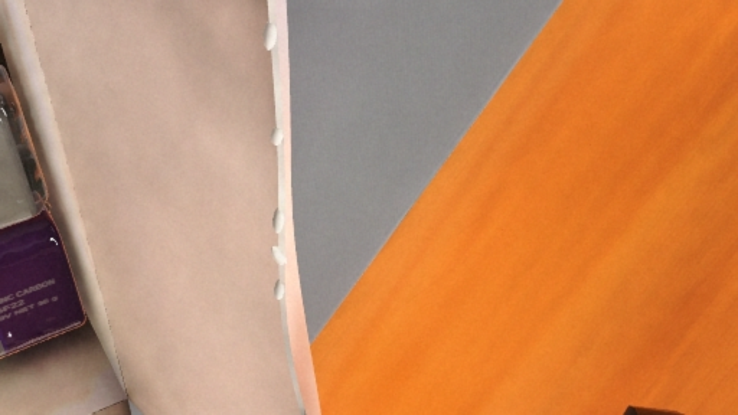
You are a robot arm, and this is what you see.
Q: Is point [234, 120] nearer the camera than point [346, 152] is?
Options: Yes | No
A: Yes
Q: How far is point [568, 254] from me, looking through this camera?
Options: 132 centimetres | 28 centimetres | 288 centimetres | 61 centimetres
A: 28 centimetres
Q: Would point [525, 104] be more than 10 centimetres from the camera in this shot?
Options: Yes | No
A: Yes
